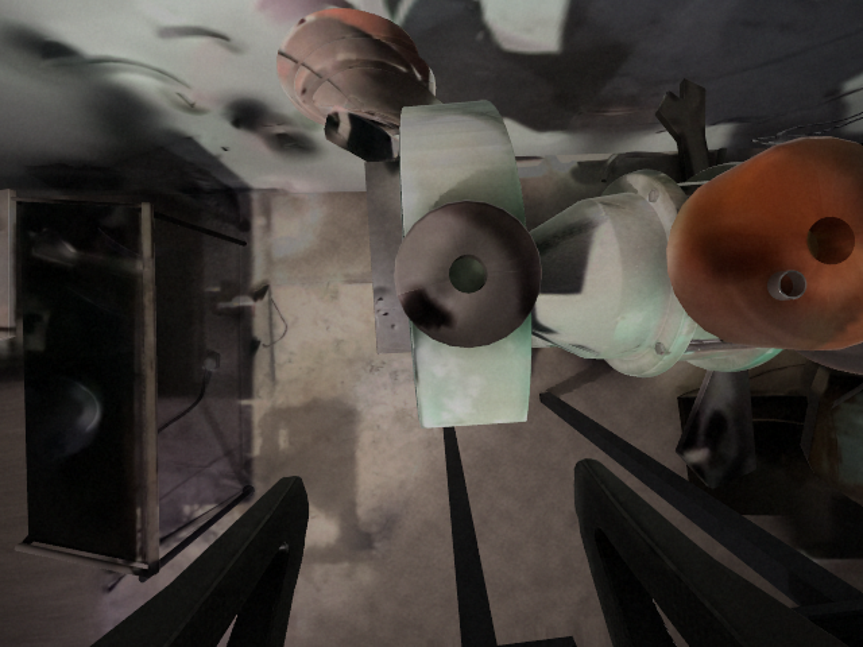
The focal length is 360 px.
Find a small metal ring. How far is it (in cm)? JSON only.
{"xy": [797, 282], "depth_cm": 14.5}
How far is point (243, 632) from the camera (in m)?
0.075
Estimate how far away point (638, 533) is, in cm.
6.6
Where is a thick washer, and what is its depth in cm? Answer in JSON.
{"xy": [479, 235], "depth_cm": 12.7}
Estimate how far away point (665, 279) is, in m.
0.197
